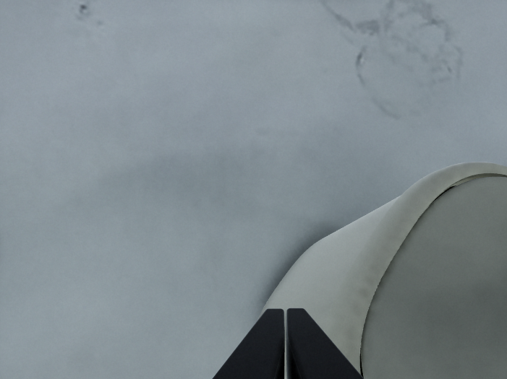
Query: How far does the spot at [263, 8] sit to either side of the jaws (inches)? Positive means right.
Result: -0.4
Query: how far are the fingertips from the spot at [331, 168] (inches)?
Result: 8.5
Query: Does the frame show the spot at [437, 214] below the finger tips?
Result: Nope.
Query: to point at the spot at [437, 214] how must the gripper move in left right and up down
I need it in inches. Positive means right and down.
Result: +2.2, -0.1
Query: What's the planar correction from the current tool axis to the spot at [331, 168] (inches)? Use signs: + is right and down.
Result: +1.3, +1.1
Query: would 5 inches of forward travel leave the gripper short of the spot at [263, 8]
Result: Yep.
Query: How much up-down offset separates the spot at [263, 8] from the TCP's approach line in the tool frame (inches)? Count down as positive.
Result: -2.7
